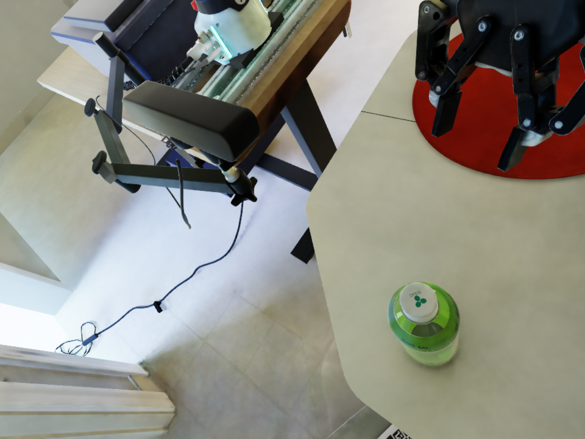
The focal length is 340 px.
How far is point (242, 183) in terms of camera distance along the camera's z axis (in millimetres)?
405

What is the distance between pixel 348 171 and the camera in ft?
2.066

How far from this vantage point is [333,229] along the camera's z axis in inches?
23.08

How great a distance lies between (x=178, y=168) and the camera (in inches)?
14.23

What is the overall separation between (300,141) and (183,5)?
48.2cm

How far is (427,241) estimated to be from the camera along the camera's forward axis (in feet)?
1.696

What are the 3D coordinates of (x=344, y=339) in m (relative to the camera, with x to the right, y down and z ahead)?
(0.075, 0.174, 0.498)

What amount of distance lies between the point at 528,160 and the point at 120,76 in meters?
0.830

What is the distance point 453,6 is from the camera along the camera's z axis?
0.827ft

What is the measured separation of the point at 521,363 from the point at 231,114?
0.432m

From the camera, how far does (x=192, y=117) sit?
29.2cm

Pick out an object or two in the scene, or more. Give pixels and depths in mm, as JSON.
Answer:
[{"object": "white bottle cap", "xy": [422, 303], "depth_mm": 285}]

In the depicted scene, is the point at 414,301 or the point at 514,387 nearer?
the point at 414,301

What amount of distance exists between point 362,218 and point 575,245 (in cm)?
28.1

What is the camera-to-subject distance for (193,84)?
92.3 centimetres

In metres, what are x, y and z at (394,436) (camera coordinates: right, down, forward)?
(0.183, 0.389, 0.617)

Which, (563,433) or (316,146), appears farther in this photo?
(316,146)

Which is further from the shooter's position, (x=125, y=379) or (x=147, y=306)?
(x=147, y=306)
